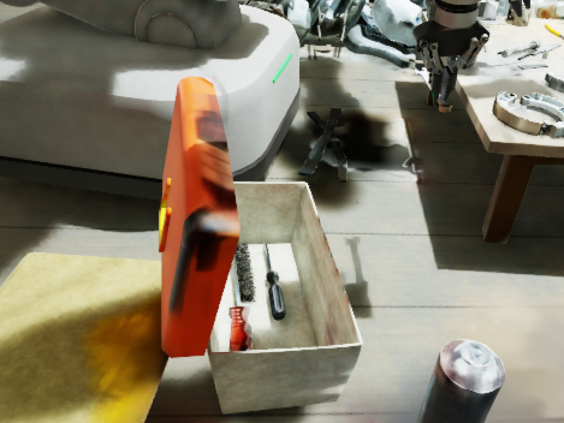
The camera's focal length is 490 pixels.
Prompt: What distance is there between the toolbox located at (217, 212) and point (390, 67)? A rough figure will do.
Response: approx. 128cm

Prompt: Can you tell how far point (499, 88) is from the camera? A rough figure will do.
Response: approx. 89cm

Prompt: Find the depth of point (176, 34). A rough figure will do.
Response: approx. 92cm

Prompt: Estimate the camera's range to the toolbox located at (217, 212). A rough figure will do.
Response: approx. 45cm

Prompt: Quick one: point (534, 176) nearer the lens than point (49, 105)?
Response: no

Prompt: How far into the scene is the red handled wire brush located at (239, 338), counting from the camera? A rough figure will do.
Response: approx. 70cm

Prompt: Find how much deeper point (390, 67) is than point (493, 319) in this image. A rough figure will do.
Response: approx. 81cm

